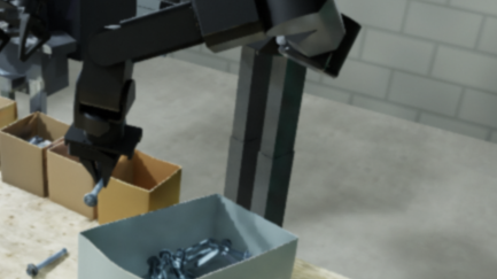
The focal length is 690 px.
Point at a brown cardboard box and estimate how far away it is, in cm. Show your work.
Location: (25, 170)
Opposite edges: (16, 186), (39, 112)
Span in the image = √((39 - 16)² + (186 - 112)²) = 77 px
Real span ≈ 15.7 cm
Depth = focal length · real span / span in the image = 690 · 15.7 / 77 = 140.7 cm
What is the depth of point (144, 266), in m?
1.119
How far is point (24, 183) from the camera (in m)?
1.306
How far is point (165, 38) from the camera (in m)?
0.904
